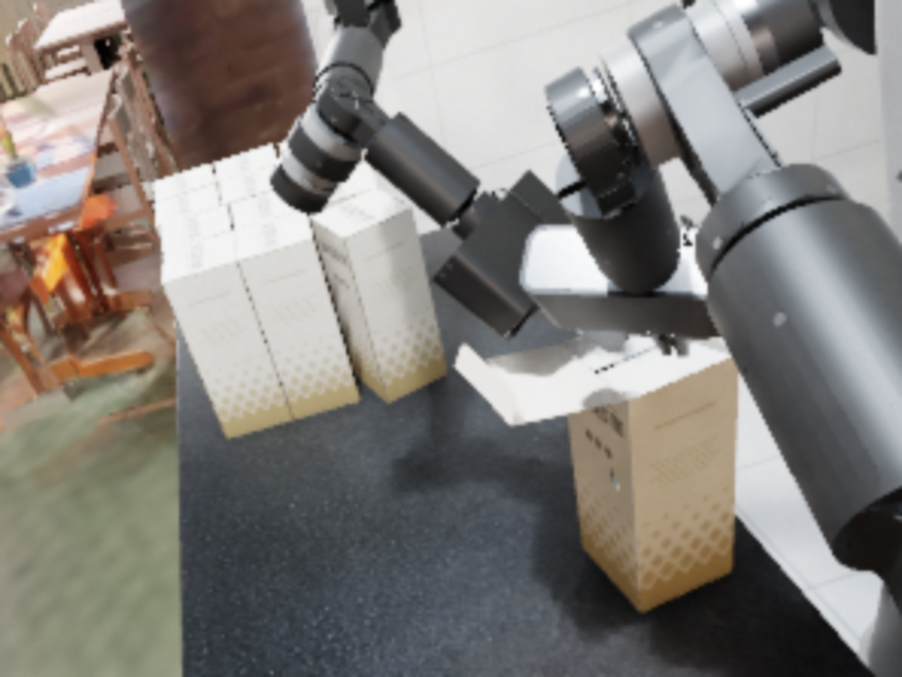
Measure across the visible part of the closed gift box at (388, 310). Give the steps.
Real size ≈ 26.9 cm
Opposite edges: (356, 197), (411, 391)
Apparent size = √((411 − 356)² + (391 − 197)²) = 202 px
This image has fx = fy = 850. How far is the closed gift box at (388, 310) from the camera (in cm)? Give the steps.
Distance = focal length × real size ÷ apparent size = 850 × 26.9 ÷ 202 = 113.2 cm
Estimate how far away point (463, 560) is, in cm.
91.1
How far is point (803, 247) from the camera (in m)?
0.27
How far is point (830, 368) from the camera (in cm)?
24.4
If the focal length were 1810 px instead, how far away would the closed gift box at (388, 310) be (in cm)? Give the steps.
Distance = focal length × real size ÷ apparent size = 1810 × 26.9 ÷ 202 = 241.0 cm
